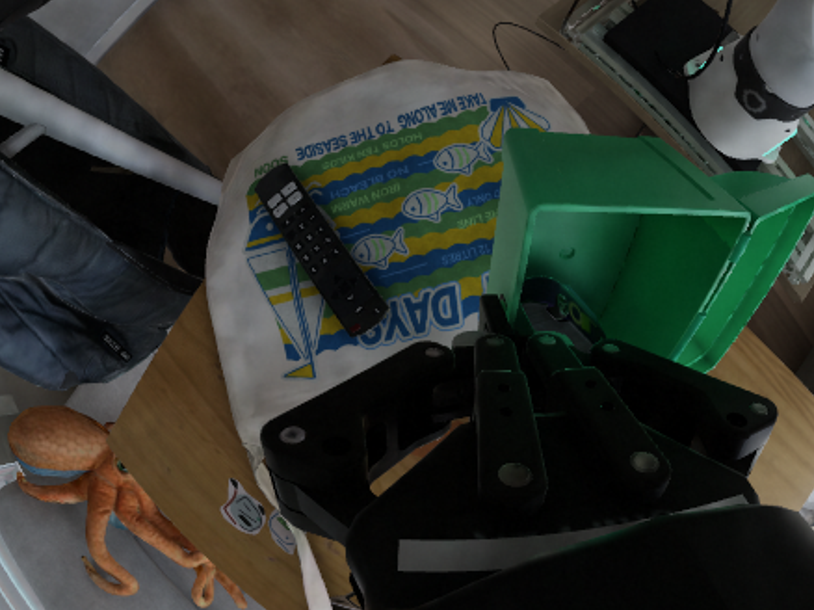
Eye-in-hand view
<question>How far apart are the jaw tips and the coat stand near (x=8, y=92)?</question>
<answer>about 17.3 inches</answer>
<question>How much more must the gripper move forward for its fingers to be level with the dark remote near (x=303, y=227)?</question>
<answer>about 6.4 inches</answer>
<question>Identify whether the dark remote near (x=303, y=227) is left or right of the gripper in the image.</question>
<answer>left</answer>
